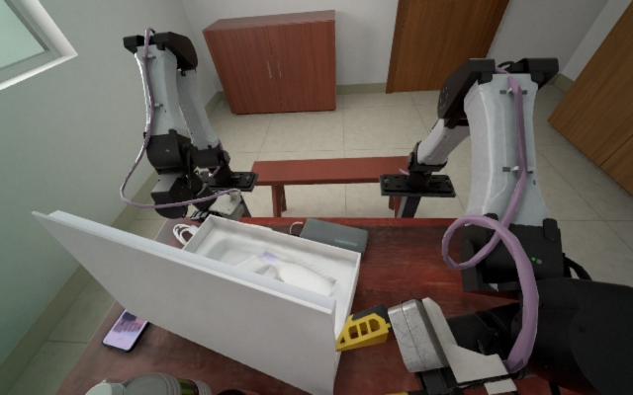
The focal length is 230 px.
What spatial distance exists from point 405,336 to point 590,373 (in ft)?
0.330

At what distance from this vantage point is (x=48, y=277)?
1.256 m

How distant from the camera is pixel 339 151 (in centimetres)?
214.3

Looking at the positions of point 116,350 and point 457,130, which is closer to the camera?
point 457,130

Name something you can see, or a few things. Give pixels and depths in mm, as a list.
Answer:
- phone [130,333]: 488 mm

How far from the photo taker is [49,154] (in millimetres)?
1263

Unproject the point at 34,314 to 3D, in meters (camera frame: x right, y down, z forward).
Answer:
(-1.442, 0.598, 1.194)

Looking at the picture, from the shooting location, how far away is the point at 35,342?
1190 mm

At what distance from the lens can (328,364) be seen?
8.89 inches

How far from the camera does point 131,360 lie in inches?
18.20

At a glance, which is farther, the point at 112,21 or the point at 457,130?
the point at 112,21

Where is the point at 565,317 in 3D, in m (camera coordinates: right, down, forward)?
(0.162, 0.078, 0.152)

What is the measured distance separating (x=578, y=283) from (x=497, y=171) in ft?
0.432

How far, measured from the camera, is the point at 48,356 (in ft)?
3.875

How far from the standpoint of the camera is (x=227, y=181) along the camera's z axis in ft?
2.506

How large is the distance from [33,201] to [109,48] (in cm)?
111.4

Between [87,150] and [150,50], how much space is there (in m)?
1.468

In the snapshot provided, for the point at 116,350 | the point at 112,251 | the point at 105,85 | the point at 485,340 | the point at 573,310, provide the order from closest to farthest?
the point at 573,310 < the point at 485,340 < the point at 112,251 < the point at 116,350 < the point at 105,85
